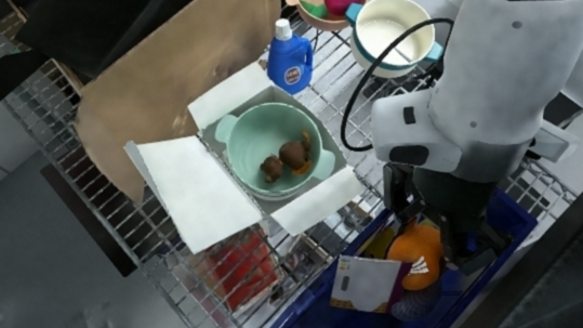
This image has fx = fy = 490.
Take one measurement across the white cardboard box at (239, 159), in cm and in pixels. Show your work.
Actual size ≈ 19.0 cm
Edges: (200, 97), (283, 228)
Size in the image = √((283 - 200)² + (228 - 97)²) = 155 px
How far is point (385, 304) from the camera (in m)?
0.57
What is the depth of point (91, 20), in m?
0.56
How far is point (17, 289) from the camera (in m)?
1.37
